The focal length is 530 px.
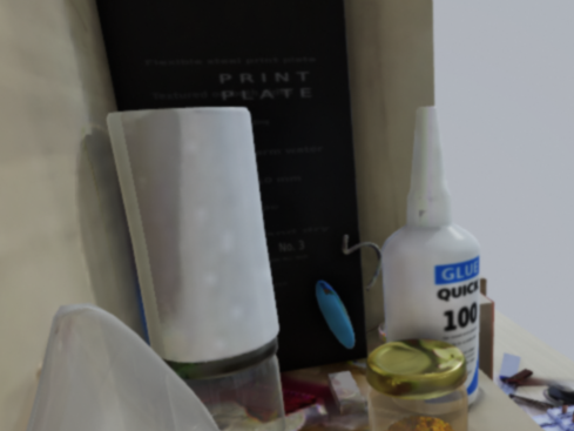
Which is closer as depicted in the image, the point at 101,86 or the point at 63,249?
the point at 63,249

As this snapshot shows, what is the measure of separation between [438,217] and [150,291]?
0.427 ft

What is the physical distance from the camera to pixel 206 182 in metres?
0.214

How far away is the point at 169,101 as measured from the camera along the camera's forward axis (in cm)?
29.8

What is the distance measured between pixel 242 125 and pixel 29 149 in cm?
8.2

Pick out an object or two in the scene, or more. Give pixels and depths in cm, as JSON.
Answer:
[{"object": "white cylinder", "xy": [217, 247], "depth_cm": 21.7}]

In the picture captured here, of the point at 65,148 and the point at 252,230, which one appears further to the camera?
the point at 252,230

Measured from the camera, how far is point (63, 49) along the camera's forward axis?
217 millimetres

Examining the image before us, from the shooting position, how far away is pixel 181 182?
0.212 m

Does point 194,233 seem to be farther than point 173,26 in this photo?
No

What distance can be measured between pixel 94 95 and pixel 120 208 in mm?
47

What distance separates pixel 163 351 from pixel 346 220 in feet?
0.441

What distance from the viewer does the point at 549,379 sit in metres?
0.904

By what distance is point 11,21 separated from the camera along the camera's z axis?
16.8 cm

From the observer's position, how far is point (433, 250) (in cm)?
23.7

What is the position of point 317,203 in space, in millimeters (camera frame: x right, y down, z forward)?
(20, -5, 313)

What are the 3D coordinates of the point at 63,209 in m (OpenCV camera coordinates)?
(-0.066, 0.000, 0.181)

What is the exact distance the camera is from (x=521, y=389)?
34.82 inches
